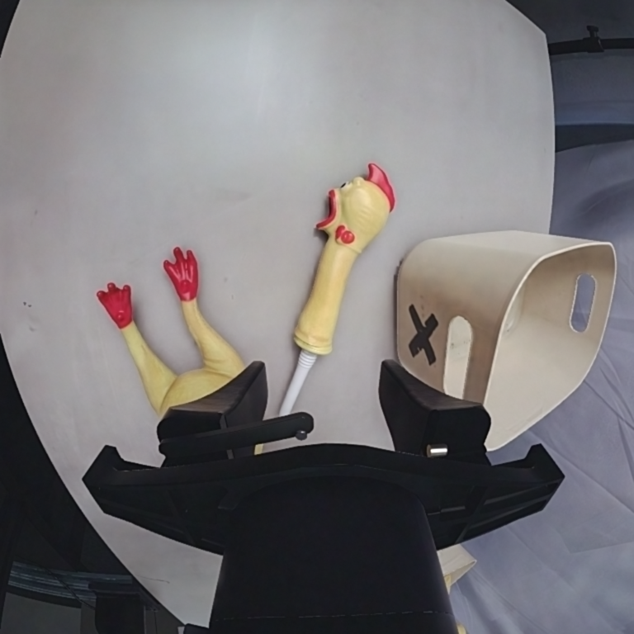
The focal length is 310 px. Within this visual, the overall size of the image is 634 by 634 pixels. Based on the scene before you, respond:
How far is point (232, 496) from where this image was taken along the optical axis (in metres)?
0.068

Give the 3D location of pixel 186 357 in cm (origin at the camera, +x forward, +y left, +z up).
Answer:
(25.9, 11.8, -3.6)

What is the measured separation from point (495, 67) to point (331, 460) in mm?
458

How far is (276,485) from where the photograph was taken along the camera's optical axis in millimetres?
66

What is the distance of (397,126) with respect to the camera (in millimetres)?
250

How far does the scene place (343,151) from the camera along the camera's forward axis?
0.799ft

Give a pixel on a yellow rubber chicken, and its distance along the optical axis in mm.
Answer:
(188,390), 219 mm

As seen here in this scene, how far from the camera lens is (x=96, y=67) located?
0.145 metres

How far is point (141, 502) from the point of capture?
0.077m

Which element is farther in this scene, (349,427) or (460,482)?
(349,427)

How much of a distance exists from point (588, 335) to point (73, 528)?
104.3 cm

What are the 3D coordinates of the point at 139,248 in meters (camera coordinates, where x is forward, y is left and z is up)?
(0.215, 0.142, 0.055)

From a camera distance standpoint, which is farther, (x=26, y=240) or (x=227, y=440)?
(x=26, y=240)

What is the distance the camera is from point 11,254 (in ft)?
0.556

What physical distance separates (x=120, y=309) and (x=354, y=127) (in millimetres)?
245

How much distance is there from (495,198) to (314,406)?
1.084 ft

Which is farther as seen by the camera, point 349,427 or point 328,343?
point 349,427

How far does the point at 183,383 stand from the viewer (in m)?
0.225
